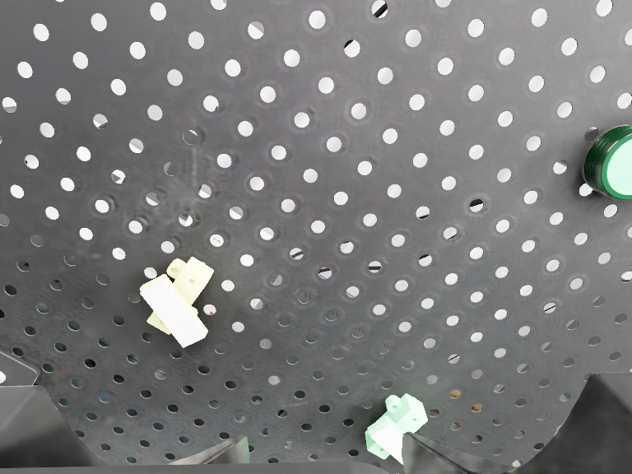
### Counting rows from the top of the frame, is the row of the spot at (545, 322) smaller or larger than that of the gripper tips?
smaller

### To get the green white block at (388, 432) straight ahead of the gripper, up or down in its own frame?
down

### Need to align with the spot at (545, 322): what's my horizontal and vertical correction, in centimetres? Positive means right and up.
[10.6, 0.9]

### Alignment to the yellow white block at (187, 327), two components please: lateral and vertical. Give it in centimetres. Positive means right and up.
[-5.9, 1.9]

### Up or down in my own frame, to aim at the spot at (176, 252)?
up

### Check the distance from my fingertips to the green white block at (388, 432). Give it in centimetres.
6.4

